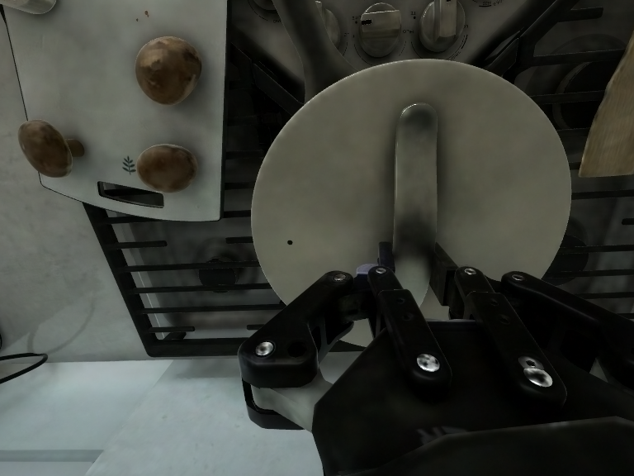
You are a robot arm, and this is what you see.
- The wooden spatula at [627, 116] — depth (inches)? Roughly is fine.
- 10 in.
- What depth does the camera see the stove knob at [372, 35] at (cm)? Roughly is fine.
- 26 cm.
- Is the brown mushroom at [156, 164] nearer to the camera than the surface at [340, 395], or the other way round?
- The surface at [340, 395].
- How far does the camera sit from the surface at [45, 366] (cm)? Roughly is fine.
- 56 cm.
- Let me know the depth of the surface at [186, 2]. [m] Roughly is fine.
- 0.27 m.
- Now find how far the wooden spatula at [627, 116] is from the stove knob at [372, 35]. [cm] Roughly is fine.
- 27 cm.
